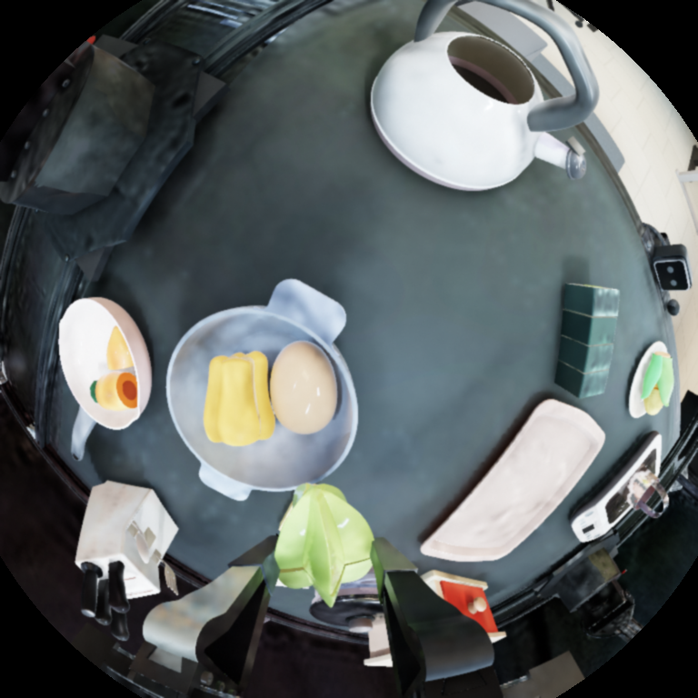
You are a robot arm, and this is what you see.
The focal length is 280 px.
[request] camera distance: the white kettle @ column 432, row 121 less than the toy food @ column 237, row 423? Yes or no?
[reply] Yes
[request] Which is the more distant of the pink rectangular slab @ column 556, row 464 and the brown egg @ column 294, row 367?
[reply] The pink rectangular slab
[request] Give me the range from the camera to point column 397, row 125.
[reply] About 125 mm
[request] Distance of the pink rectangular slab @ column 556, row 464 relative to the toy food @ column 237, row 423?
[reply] About 313 mm
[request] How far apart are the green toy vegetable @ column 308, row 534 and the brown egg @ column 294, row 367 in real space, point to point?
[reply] About 89 mm
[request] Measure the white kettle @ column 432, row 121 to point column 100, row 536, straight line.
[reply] About 421 mm
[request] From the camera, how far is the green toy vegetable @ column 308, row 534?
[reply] About 93 mm
